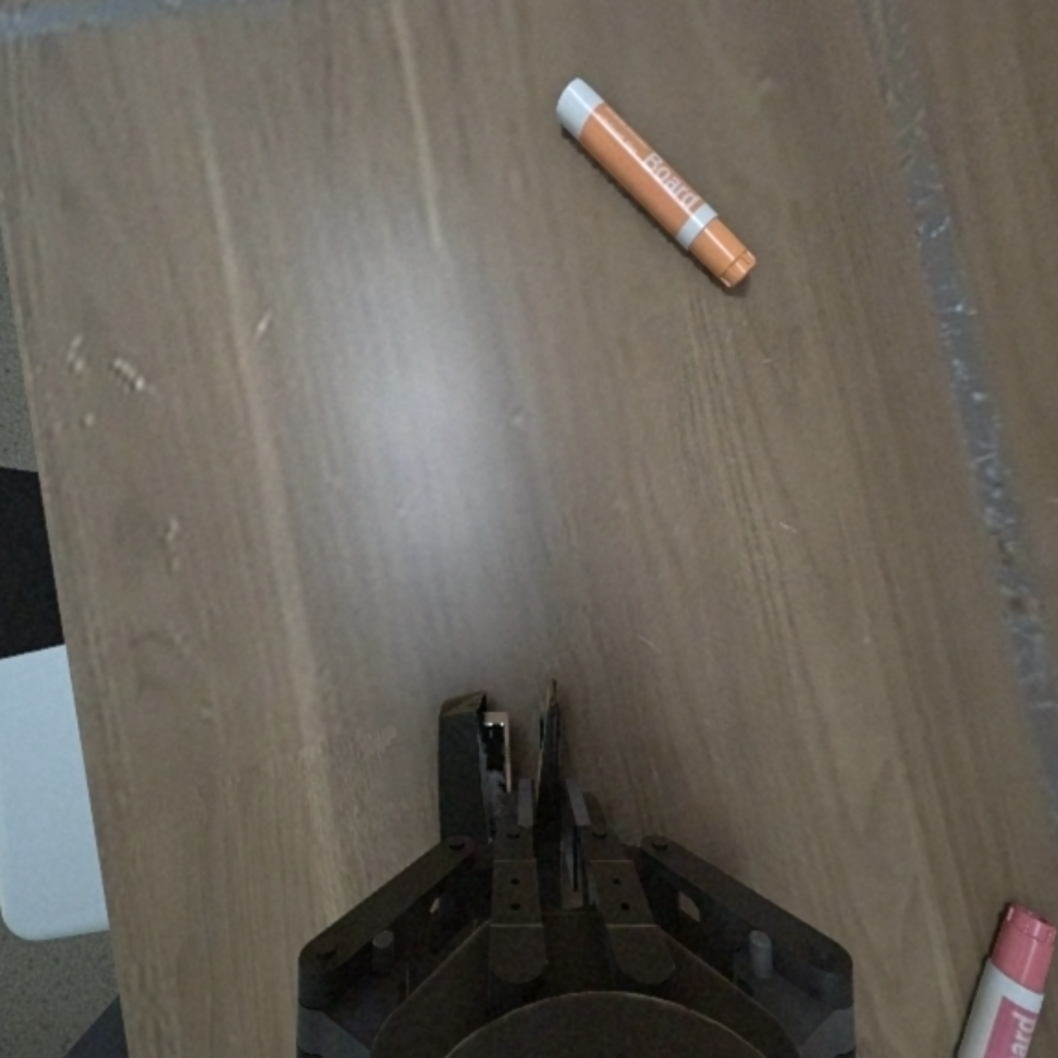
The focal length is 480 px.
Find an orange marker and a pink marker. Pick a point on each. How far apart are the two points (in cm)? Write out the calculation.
Orange marker: pixel (646, 165), depth ≈ 22.3 cm
Pink marker: pixel (1010, 1020), depth ≈ 21.2 cm
Difference in the image plane ≈ 41.7 cm
Depth difference = 22.3 - 21.2 = 1.1 cm
Straight-line distance = √(difference in the image plane² + depth difference²) = √(41.7² + 1.1²) = 41.7 cm
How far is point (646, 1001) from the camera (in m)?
0.07
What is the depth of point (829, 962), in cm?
10.8
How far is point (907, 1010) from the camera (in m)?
0.23
